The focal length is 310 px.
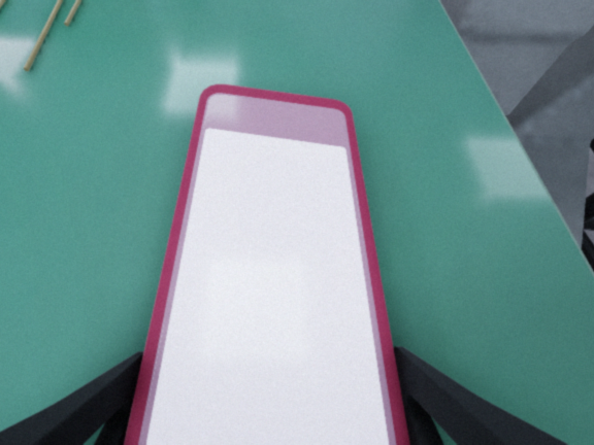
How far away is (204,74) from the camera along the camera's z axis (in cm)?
19.9

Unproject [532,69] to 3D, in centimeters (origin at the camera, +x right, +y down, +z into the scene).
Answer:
(30.6, -20.0, 41.8)

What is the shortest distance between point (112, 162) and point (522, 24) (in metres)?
0.442

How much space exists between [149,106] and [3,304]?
0.122 meters

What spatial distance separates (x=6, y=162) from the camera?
152mm

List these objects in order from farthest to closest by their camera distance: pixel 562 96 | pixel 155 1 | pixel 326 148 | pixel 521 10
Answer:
pixel 562 96
pixel 521 10
pixel 155 1
pixel 326 148

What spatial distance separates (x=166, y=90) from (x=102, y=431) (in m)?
0.177

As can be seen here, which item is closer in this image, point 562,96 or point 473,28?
point 473,28

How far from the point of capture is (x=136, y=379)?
0.310ft

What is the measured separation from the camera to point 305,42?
0.225 m

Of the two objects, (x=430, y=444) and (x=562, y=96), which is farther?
(x=562, y=96)

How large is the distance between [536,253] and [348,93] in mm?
136

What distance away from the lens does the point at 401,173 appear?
0.171 metres

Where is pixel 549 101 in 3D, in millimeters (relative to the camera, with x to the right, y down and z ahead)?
(410, -198, 525)

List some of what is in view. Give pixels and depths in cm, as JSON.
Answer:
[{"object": "thin tan rod", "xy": [45, 29], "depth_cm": 20.6}]

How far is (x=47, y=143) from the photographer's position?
0.160 m

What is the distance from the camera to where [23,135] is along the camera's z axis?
0.162 m

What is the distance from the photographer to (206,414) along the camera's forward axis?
90mm
